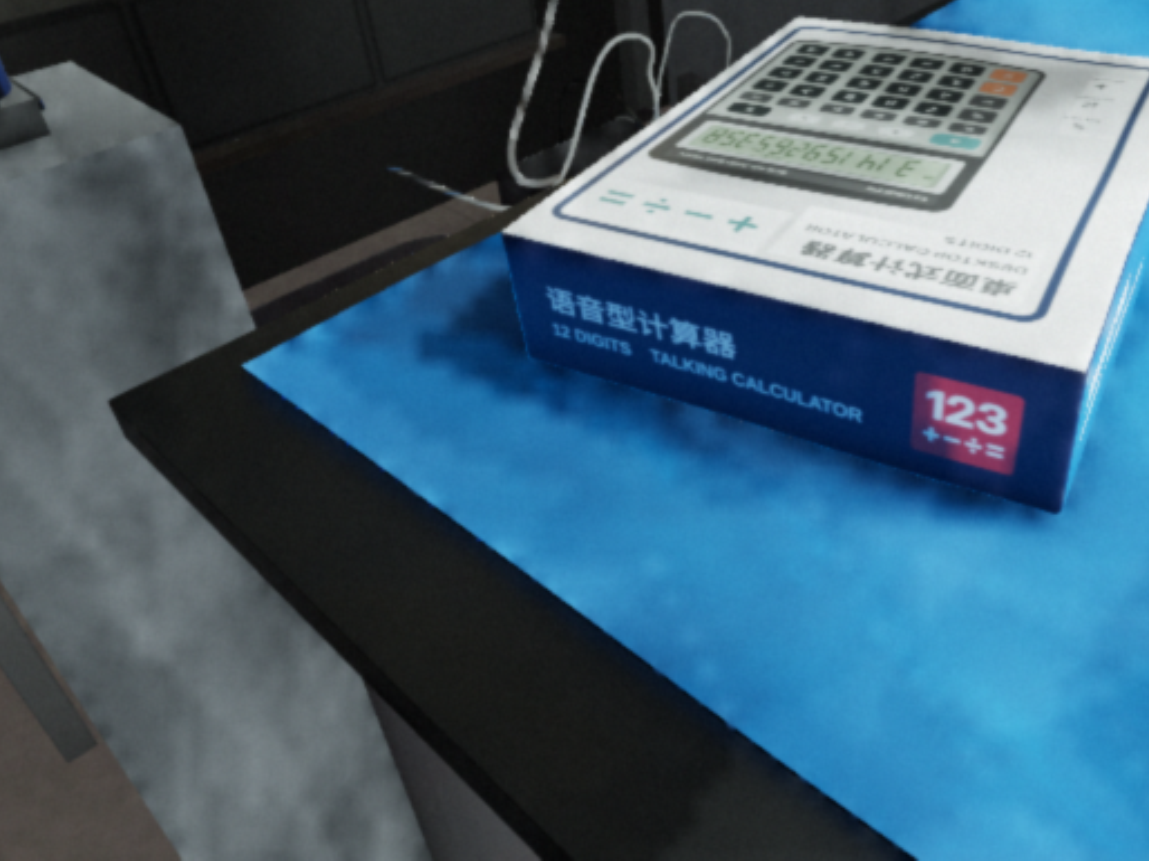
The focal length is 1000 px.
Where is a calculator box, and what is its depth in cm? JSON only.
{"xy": [814, 249], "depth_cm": 22.7}
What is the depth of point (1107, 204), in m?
0.236
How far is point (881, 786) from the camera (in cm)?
16.1
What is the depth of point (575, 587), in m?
0.199
